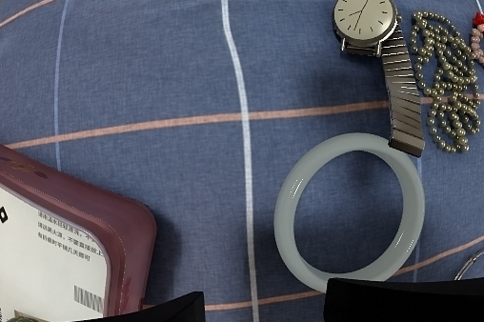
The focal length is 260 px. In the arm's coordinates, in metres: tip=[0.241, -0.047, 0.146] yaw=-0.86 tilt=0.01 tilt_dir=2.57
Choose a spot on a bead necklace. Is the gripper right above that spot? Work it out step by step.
Bead necklace: pixel (421, 23)
Going straight down, the gripper lands at: (257, 250)
Offset right in the picture ≈ 0.092 m
Offset up in the picture ≈ 0.116 m
Picture right, in the arm's axes = (cos(yaw), sin(yaw)) = (cos(-0.86), sin(-0.86)) = (0.652, -0.758)
Picture up, in the arm's axes = (-sin(yaw), cos(yaw)) = (0.758, 0.652)
Move = offset right × picture right + offset up × picture up = 0.092 × (0.652, -0.758) + 0.116 × (0.758, 0.652) = (0.148, 0.006) m
Target = tip + move = (0.241, -0.047) + (0.148, 0.006) = (0.389, -0.041) m
Length of the move = √(0.148² + 0.006²) = 0.148 m
Lined up (within 0.02 m)? 0.148 ≥ 0.02, so no
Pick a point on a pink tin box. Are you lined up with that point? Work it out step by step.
Pink tin box: pixel (75, 198)
Going straight down, the gripper lands at: (257, 250)
Offset right in the picture ≈ -0.074 m
Offset up in the picture ≈ 0.026 m
Picture right, in the arm's axes = (cos(yaw), sin(yaw)) = (cos(-0.86), sin(-0.86)) = (0.652, -0.758)
Picture up, in the arm's axes = (-sin(yaw), cos(yaw)) = (0.758, 0.652)
Move = offset right × picture right + offset up × picture up = -0.074 × (0.652, -0.758) + 0.026 × (0.758, 0.652) = (-0.029, 0.073) m
Target = tip + move = (0.241, -0.047) + (-0.029, 0.073) = (0.212, 0.026) m
Length of the move = √((-0.029)² + 0.073²) = 0.079 m
Lined up (within 0.02 m)? 0.079 ≥ 0.02, so no
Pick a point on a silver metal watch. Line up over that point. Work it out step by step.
Silver metal watch: pixel (360, 7)
Going straight down, the gripper lands at: (257, 250)
Offset right in the picture ≈ 0.048 m
Offset up in the picture ≈ 0.113 m
Picture right, in the arm's axes = (cos(yaw), sin(yaw)) = (cos(-0.86), sin(-0.86)) = (0.652, -0.758)
Picture up, in the arm's axes = (-sin(yaw), cos(yaw)) = (0.758, 0.652)
Move = offset right × picture right + offset up × picture up = 0.048 × (0.652, -0.758) + 0.113 × (0.758, 0.652) = (0.117, 0.037) m
Target = tip + move = (0.241, -0.047) + (0.117, 0.037) = (0.358, -0.010) m
Length of the move = √(0.117² + 0.037²) = 0.123 m
Lined up before the move (within 0.02 m)? 0.123 ≥ 0.02, so no
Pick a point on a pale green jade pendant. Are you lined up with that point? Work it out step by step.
Pale green jade pendant: pixel (475, 37)
Going straight down, the gripper lands at: (257, 250)
Offset right in the picture ≈ 0.147 m
Offset up in the picture ≈ 0.120 m
Picture right, in the arm's axes = (cos(yaw), sin(yaw)) = (cos(-0.86), sin(-0.86)) = (0.652, -0.758)
Picture up, in the arm's axes = (-sin(yaw), cos(yaw)) = (0.758, 0.652)
Move = offset right × picture right + offset up × picture up = 0.147 × (0.652, -0.758) + 0.120 × (0.758, 0.652) = (0.187, -0.033) m
Target = tip + move = (0.241, -0.047) + (0.187, -0.033) = (0.428, -0.080) m
Length of the move = √(0.187² + (-0.033)²) = 0.190 m
Lined up (within 0.02 m)? 0.190 ≥ 0.02, so no
